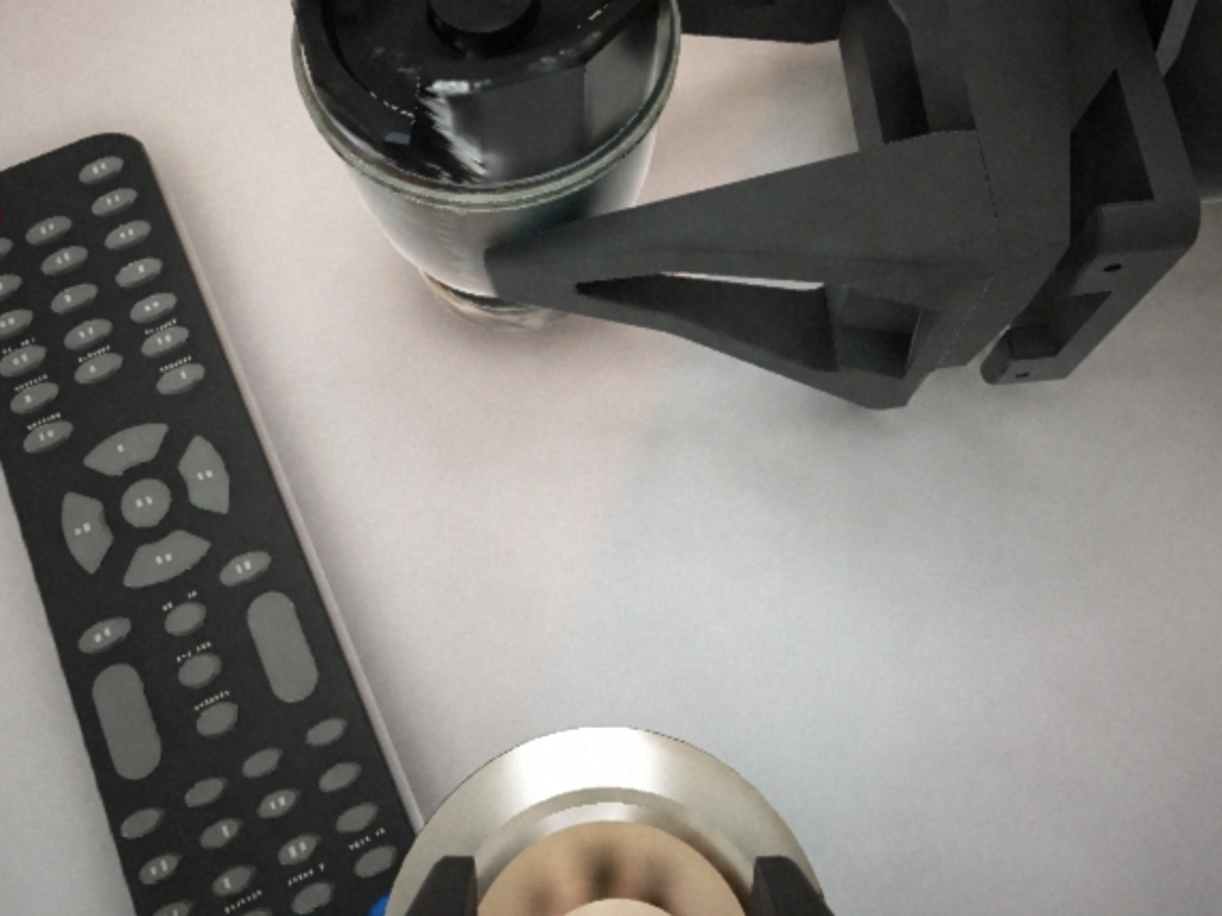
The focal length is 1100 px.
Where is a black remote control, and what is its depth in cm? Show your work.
Position in the image: (208, 598)
Edges: (43, 611), (307, 532)
Apparent size = sqrt((307 - 43)^2 + (611 - 532)^2) = 276 px
Physical size ≈ 4.9 cm
Distance from the camera = focal length * physical size / apparent size = 1100 * 4.9 / 276 = 19.5 cm
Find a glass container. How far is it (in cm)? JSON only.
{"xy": [521, 90], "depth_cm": 14.6}
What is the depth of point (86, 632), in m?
0.20
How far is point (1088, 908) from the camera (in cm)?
19.8
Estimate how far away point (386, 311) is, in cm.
24.2
